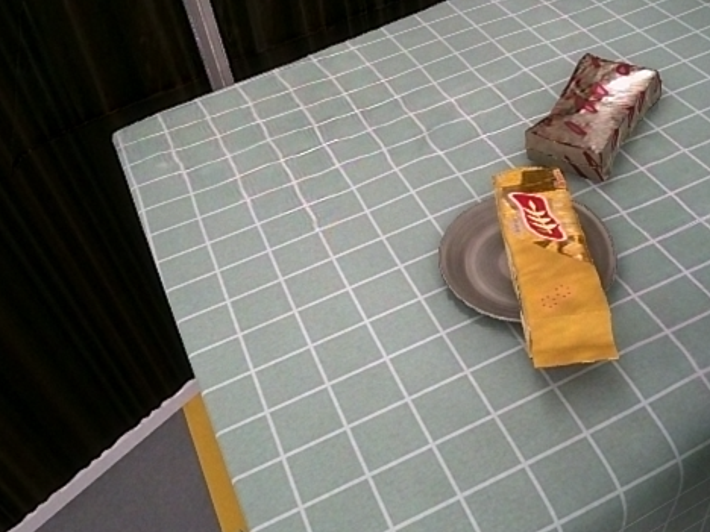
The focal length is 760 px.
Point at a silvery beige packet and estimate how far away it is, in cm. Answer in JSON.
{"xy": [572, 123], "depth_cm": 69.6}
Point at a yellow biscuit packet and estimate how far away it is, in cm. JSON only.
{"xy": [575, 293], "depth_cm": 51.6}
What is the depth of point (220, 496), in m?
1.226
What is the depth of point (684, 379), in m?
0.521
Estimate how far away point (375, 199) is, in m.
0.700
